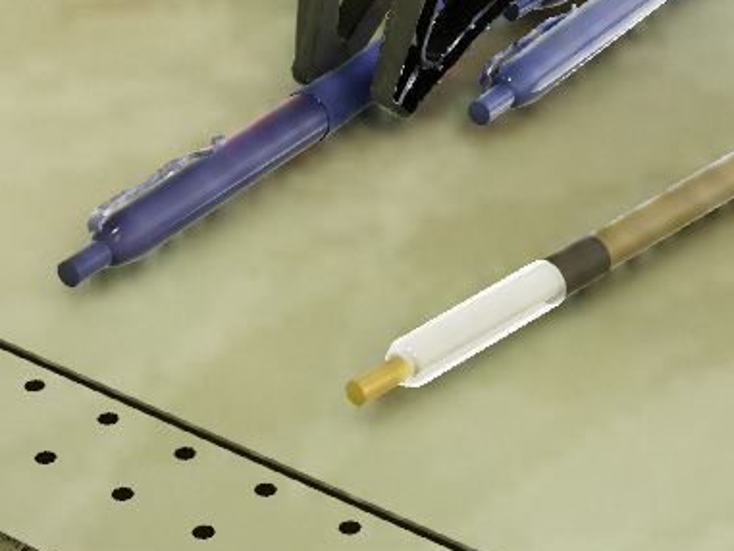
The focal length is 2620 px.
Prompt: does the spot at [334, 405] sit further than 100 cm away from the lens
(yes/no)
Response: no

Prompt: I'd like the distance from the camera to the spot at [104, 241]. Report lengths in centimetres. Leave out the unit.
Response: 54.8

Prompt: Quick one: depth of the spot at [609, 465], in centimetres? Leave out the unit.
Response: 48.5

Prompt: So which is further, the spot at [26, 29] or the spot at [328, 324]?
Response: spot at [26, 29]

